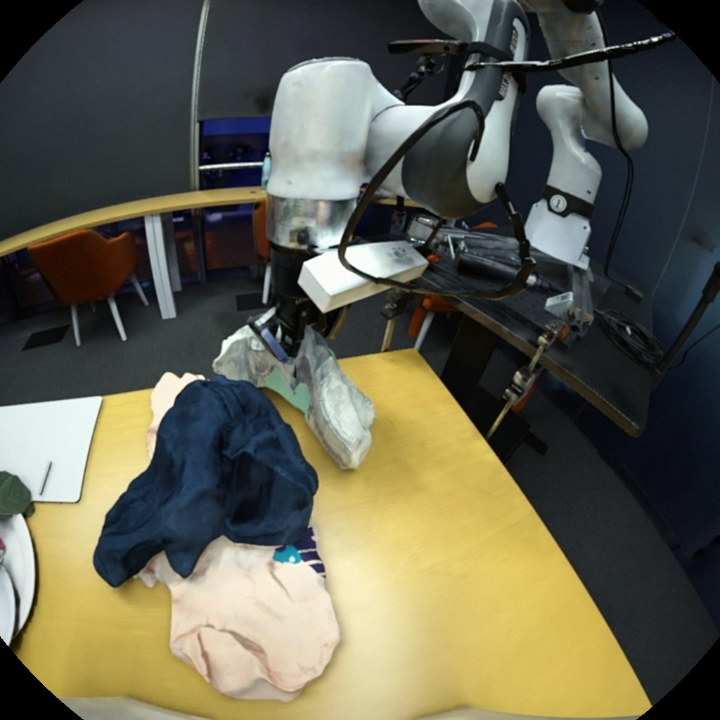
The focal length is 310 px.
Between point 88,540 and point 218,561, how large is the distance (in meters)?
0.19

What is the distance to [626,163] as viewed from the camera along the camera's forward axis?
90.0 cm

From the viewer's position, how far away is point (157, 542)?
0.23 meters

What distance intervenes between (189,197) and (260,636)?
2.09 metres

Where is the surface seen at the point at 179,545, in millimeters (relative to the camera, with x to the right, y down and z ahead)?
(-172, 177, 227)

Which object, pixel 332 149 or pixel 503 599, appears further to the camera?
pixel 503 599

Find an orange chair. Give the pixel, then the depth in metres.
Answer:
(80, 271), 1.136 metres

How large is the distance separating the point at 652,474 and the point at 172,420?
1953 mm

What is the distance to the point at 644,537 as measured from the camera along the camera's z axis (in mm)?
947

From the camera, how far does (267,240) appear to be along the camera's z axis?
5.625 feet

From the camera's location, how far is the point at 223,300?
203.7 centimetres

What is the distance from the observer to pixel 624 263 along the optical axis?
1093 mm

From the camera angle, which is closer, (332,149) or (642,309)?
(332,149)

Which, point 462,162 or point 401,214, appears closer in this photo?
point 462,162

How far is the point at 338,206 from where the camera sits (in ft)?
0.81

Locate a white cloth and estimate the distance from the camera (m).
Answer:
(322, 373), 0.337 m

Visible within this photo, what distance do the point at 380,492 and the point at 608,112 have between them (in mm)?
749

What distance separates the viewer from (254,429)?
32.9 cm

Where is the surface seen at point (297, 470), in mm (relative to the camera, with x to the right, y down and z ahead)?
(-60, 105, 283)
